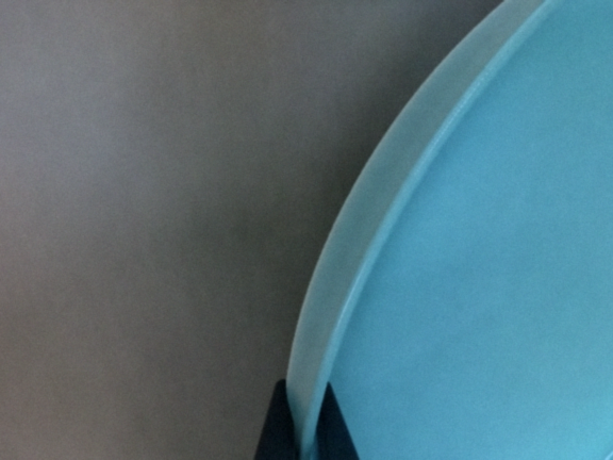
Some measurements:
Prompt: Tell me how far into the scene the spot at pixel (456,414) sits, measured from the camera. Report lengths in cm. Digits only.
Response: 11.5

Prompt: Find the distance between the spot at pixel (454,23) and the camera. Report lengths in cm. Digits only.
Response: 11.9

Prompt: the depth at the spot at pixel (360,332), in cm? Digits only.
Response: 9.0

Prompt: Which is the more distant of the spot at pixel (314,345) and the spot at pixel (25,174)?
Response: spot at pixel (25,174)

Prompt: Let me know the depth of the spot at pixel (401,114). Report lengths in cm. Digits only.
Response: 7.0

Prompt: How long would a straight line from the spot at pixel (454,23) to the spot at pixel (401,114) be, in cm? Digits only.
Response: 6.5

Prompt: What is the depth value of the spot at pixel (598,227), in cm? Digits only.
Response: 11.5

